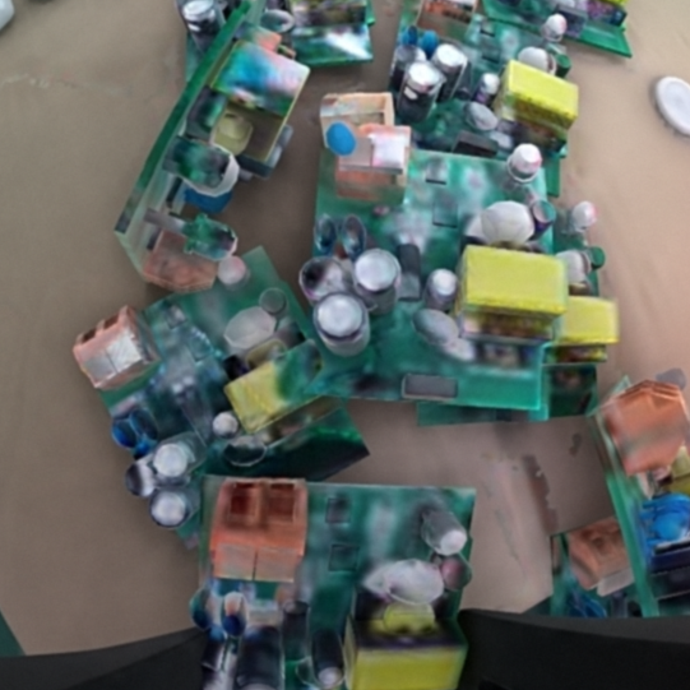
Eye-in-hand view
For this image, is the green circuit board at pixel [330, 620] less than 6.9 inches away from the camera? Answer yes or no.
Answer: Yes
For this image, is point [240, 459] less than 2 inches away from the camera? Answer yes or no.
Answer: No
For this image, is point [60, 288] less than 3 inches away from the camera? Answer yes or no.
Answer: No
For this image, is point [180, 404] less than 1.7 inches away from the camera? Answer yes or no.
Answer: No
For this image, is point [308, 443] less than 7.1 inches away from the camera? Answer yes or no.
Answer: Yes
For this image, is point [38, 540] less than 2 inches away from the camera? Answer yes or no.
Answer: No
distance from camera to point [23, 375], in inches?
Answer: 3.7
If you stretched a string from the green circuit board at pixel [330, 620] straight to point [180, 404], how long would it be, in inches?
Answer: 2.0
